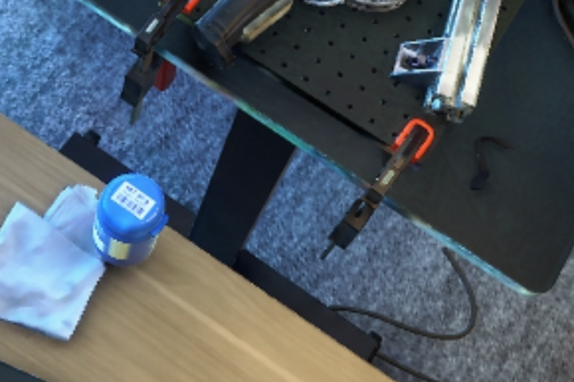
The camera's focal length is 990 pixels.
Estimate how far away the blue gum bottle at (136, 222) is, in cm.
81.5
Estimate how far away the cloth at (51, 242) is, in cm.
90.1
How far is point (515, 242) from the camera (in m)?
0.936
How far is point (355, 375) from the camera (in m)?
0.870
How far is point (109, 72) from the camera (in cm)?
179.7
